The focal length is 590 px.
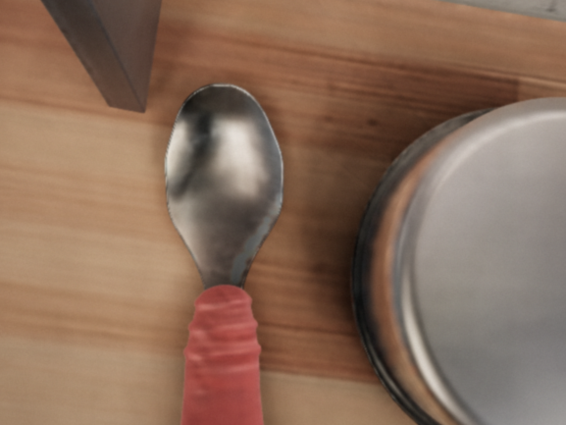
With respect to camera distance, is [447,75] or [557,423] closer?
[557,423]

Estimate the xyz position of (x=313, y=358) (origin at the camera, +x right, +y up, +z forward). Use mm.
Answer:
(8, -39, 158)

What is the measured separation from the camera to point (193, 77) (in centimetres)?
16.4

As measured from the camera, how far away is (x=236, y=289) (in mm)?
150

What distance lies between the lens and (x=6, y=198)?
156 millimetres

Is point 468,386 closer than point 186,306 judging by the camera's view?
Yes

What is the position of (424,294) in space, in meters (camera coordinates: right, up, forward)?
(0.032, -0.019, 0.133)

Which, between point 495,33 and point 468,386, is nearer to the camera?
point 468,386

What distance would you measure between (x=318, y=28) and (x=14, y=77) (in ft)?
0.277

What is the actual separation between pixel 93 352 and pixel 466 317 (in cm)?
9.4

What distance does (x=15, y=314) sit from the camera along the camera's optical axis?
0.504 feet

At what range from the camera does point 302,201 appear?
0.163 metres

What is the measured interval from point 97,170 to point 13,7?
51mm

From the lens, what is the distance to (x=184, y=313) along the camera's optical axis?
0.515 ft

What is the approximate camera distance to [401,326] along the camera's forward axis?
134 millimetres

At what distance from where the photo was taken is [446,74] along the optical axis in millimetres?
170
